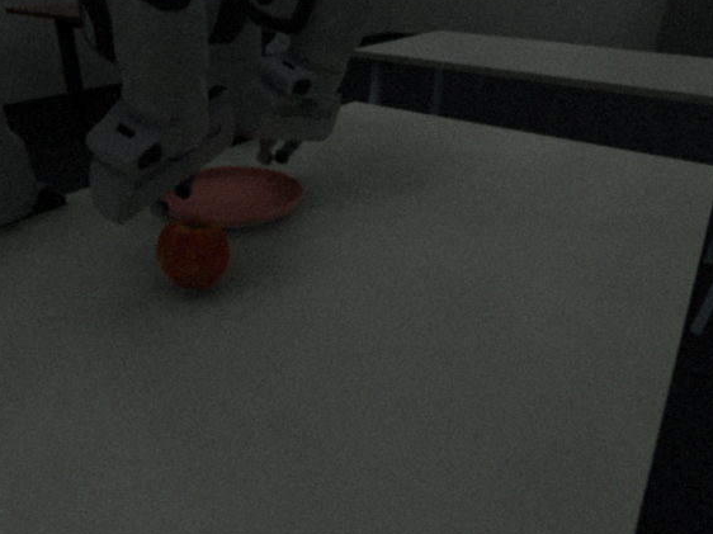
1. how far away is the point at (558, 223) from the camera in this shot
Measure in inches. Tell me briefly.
Somewhere near 32.2 in.
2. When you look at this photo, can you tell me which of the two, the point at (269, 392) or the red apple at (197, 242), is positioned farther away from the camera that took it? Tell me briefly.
The farther one is the red apple at (197, 242).
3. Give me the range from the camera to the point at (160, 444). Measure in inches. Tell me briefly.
17.1 in.
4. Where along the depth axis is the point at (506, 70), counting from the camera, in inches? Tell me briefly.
Close to 73.5 in.
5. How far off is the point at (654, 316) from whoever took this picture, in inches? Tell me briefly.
Somewhere near 24.4 in.
